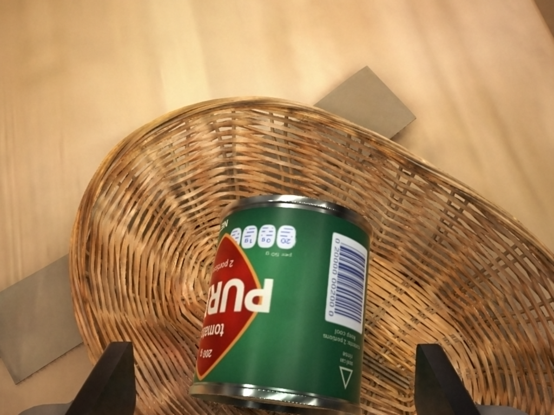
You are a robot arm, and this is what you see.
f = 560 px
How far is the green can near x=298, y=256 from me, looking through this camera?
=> ~0.21 meters
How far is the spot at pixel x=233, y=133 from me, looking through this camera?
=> ~0.26 meters
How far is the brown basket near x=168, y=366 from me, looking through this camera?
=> ~0.24 meters
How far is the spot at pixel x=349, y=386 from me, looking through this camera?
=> ~0.20 meters
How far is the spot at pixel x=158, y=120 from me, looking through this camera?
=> ~0.25 meters
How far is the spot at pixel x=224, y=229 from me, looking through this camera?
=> ~0.23 meters
